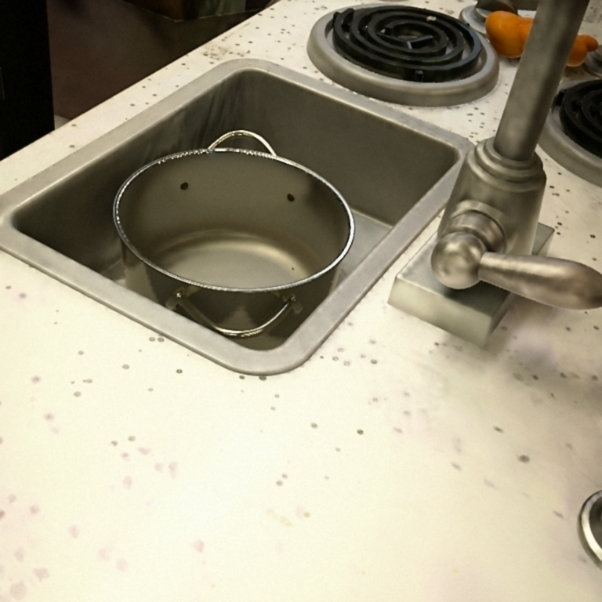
depth of the spot at 28,575 = 323 mm.
d(the tap spout located at 559,29, the tap lever located at 458,266) = 105 mm.
range to the tap spout located at 559,29 = 379 mm.
the spot at 28,575–the spot at 288,3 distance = 504 mm.
